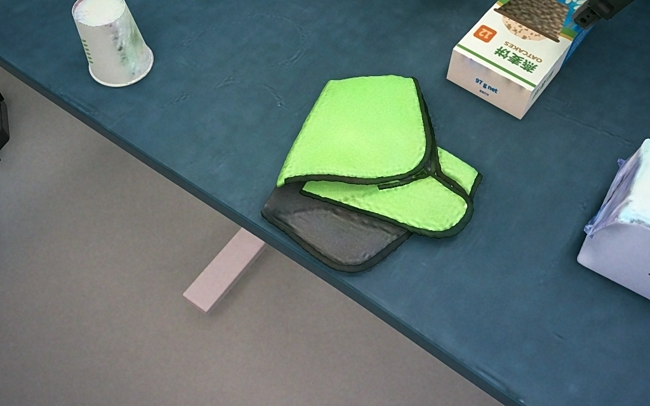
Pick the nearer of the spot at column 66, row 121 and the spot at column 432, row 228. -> spot at column 432, row 228
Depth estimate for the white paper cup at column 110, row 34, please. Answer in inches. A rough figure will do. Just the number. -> 25
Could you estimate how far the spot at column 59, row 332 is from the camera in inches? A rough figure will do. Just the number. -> 52
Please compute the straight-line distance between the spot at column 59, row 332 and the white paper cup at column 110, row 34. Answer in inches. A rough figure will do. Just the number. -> 35
